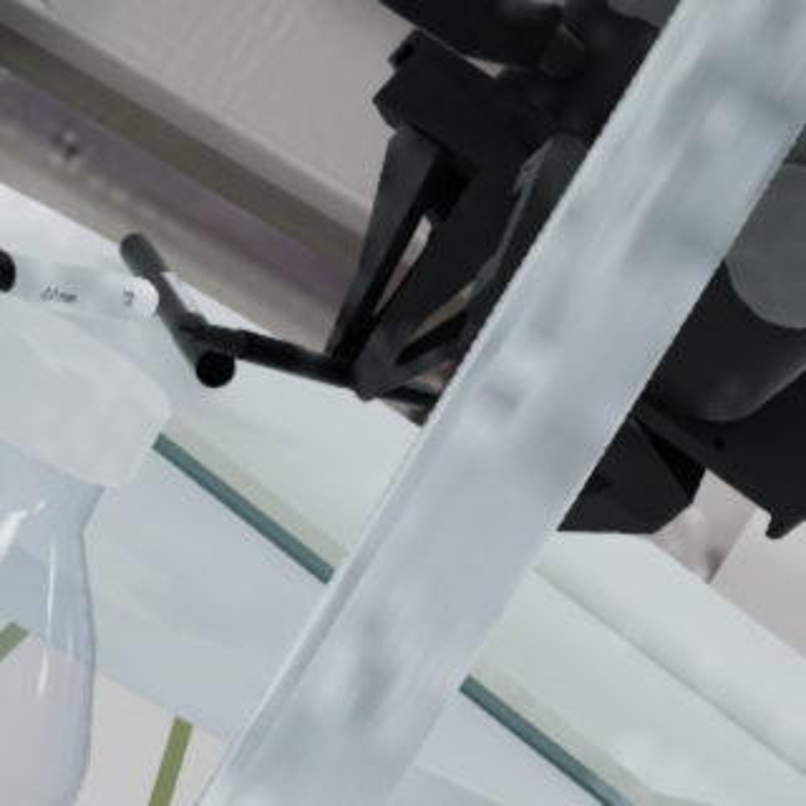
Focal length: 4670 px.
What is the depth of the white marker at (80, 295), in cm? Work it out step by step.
Physical size: about 1.5 cm
Edge pixels: (77, 314), (86, 267)
Apparent size = sqrt((86 - 77)^2 + (314 - 267)^2) = 48 px
Distance from the camera = focal length * physical size / apparent size = 4670 * 1.5 / 48 = 145.9 cm
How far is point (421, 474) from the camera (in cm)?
95.1
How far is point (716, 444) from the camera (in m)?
1.164
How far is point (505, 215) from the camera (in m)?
1.444
